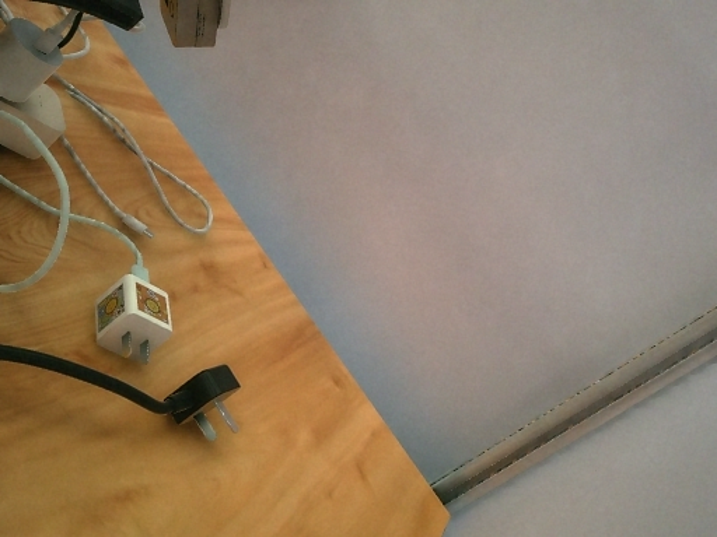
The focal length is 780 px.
The image puts the white square plug near (143, 315) at a depth of 434 millimetres.
Seen from the camera, of pixel (164, 403) and pixel (139, 30) the further one is pixel (139, 30).
The segment joining pixel (98, 6) and the white square plug near (143, 315) has a length of 164 millimetres.
The z-distance from the camera to the black plug near (203, 390) is 438 millimetres.
In this image, the depth of the thick black cable near (122, 390) is roughly 386 millimetres.
From the camera's viewpoint, the closer of pixel (192, 197) and pixel (98, 6) is pixel (98, 6).
